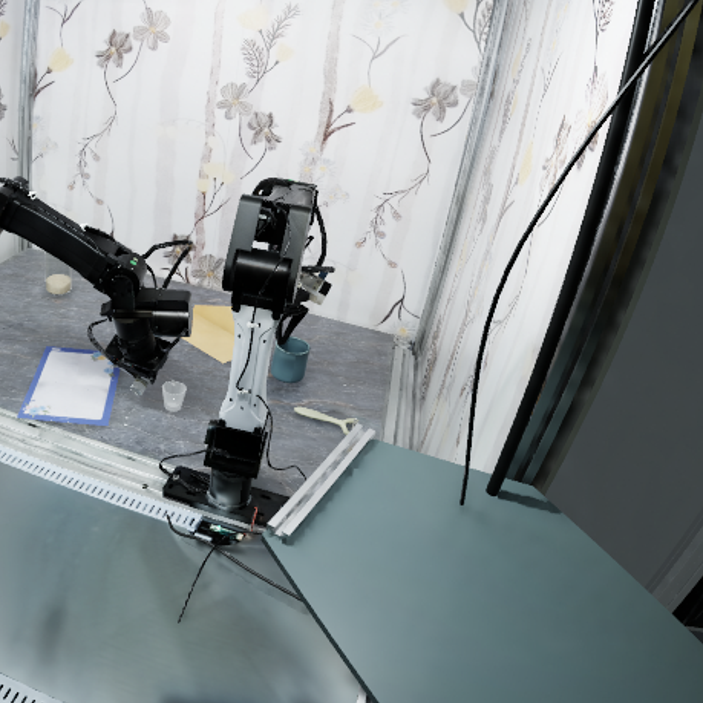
the white letter at 60,394 distance from viewpoint:
3.4ft.
the spot at 394,627 distance from viewpoint:
1.1ft.
the spot at 608,251 distance from viewpoint:
1.4ft.
the spot at 455,250 distance from viewpoint:
4.7ft.
